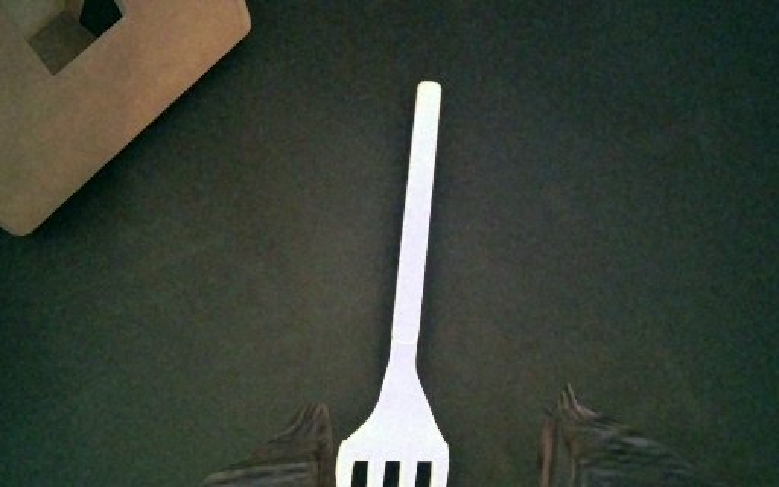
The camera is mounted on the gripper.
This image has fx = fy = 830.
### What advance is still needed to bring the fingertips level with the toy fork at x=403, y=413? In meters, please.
about 0.05 m

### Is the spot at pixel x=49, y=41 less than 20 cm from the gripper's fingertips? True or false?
true

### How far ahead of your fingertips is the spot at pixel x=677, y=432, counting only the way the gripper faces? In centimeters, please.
about 5 cm

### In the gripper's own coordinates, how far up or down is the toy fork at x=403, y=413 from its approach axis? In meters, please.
down 0.04 m

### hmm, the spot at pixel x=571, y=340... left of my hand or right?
right

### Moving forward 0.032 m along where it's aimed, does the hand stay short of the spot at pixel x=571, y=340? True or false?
true

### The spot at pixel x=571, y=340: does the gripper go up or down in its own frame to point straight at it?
down

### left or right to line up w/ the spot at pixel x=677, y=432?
right

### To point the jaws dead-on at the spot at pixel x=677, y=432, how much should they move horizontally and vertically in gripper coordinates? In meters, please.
right 0.05 m, then down 0.05 m

